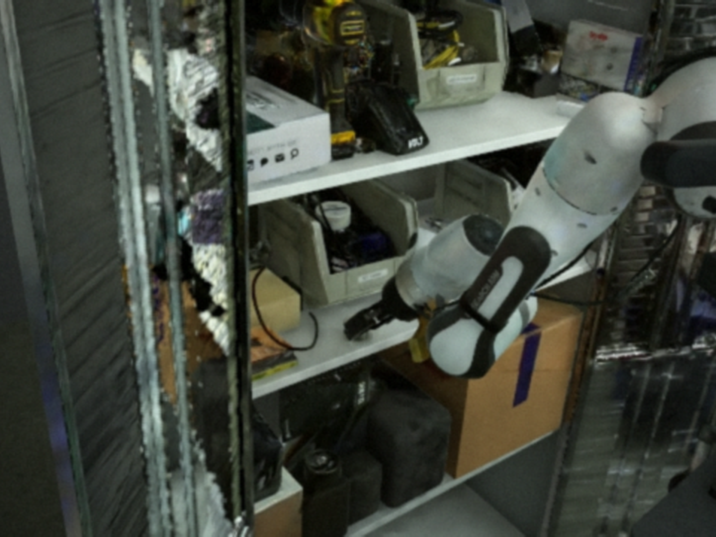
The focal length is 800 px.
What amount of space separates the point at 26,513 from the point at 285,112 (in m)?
1.79

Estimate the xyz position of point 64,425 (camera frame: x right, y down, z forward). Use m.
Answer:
(-0.234, 0.126, 0.651)

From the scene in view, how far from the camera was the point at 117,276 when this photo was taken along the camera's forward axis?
0.73 meters

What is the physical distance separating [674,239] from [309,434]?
0.84 metres

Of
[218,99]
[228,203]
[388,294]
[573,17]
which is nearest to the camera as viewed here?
[218,99]

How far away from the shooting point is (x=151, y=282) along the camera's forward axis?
770 millimetres

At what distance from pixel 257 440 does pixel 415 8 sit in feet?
2.81

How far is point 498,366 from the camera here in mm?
1573

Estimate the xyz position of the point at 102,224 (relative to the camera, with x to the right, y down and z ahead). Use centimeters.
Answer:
(-21.6, -3.7, 68.9)

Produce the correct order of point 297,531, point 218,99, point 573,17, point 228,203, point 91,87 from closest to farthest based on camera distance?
point 91,87
point 218,99
point 228,203
point 297,531
point 573,17

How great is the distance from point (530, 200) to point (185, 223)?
0.39 metres

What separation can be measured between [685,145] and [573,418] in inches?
52.97

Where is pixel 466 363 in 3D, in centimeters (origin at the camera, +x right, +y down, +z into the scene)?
(13.8, 12.1, 101.1)

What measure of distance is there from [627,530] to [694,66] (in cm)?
152.9

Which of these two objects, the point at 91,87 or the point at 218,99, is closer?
the point at 91,87

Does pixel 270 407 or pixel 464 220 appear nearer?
pixel 464 220

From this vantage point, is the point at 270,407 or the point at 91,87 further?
the point at 270,407

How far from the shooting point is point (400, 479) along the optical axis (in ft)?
5.01

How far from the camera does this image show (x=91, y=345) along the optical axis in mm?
703

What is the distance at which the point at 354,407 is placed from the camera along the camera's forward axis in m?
1.50

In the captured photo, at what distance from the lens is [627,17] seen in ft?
4.82

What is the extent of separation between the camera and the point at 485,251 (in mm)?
1027

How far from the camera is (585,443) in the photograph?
1845 millimetres
